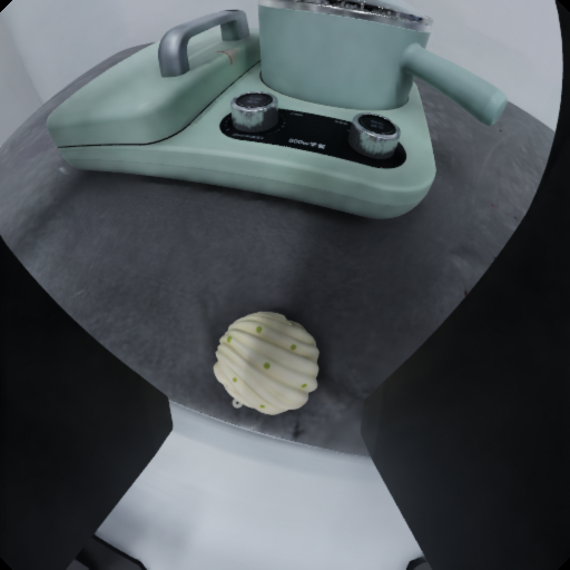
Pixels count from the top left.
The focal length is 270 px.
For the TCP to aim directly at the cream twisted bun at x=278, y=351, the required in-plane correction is 0.003 m right and 0.003 m up.
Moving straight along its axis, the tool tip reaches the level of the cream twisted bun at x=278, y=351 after 0.054 m.
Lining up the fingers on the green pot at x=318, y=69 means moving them 0.032 m right and 0.195 m up.
